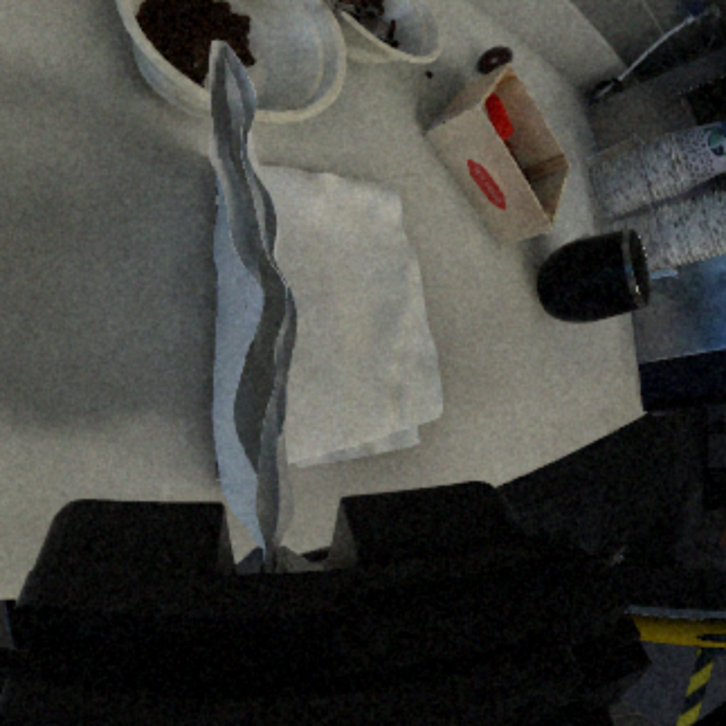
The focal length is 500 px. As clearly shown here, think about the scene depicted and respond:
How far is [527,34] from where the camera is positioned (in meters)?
0.625

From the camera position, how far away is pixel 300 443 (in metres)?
0.289

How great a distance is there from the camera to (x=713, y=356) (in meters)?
0.653

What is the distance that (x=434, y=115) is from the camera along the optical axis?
43.0cm

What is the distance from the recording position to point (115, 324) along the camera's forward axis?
22.3 cm

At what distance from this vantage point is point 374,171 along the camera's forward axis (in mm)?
360

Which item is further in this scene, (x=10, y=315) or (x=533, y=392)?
(x=533, y=392)

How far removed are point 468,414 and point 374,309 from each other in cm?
13.6

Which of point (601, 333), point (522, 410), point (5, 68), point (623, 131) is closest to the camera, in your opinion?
point (5, 68)

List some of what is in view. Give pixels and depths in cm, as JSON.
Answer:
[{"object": "white paper towel", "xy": [302, 300], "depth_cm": 29.4}, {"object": "wooden box", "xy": [515, 207], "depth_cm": 42.3}]

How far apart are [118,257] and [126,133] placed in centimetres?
7.3

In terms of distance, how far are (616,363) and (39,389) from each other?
2.337ft

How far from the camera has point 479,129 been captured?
380 mm

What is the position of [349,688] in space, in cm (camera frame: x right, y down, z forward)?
(0.0, 2.9, 3.8)

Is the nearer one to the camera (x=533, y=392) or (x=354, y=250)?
(x=354, y=250)

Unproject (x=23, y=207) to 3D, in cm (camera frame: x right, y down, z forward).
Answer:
(-16.1, -7.2, 19.1)

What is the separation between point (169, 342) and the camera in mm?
242

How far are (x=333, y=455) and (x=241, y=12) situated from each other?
0.993 feet
